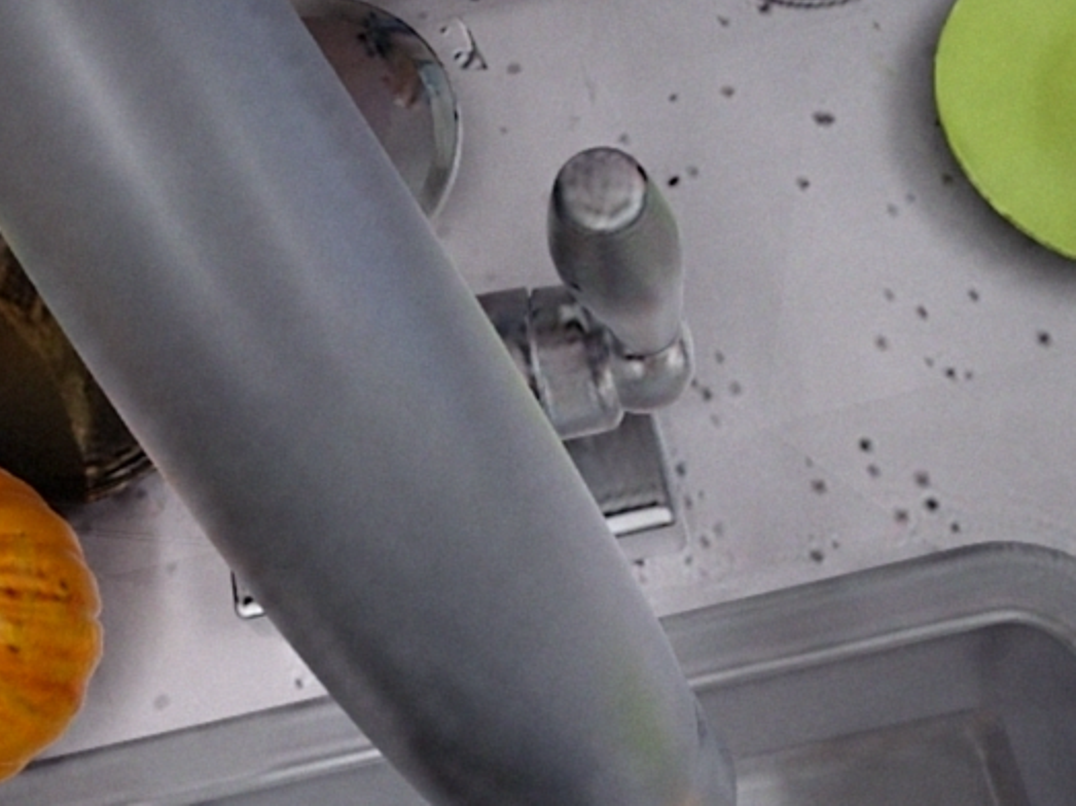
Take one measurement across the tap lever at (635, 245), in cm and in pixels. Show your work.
True span ≈ 2.0 cm
Endpoints: (561, 283), (678, 224)
Span in pixels = sqrt((678 - 561)^2 + (283 - 224)^2) = 131 px
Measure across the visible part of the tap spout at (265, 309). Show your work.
True span ≈ 1.9 cm
Endpoints: (114, 404), (423, 211)
Span in pixels = sqrt((423 - 114)^2 + (404 - 211)^2) = 364 px
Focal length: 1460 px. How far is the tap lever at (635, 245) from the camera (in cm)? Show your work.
Depth = focal length * true span / span in pixels = 1460 * 2.0 / 131 = 22.3 cm
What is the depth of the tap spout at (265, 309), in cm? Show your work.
Depth = focal length * true span / span in pixels = 1460 * 1.9 / 364 = 7.6 cm
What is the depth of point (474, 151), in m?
0.336
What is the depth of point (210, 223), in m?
0.071
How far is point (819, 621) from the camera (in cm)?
27.4
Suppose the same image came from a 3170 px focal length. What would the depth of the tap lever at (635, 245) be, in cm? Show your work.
Depth = focal length * true span / span in pixels = 3170 * 2.0 / 131 = 48.4 cm
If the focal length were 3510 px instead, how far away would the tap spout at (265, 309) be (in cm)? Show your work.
Depth = focal length * true span / span in pixels = 3510 * 1.9 / 364 = 18.3 cm
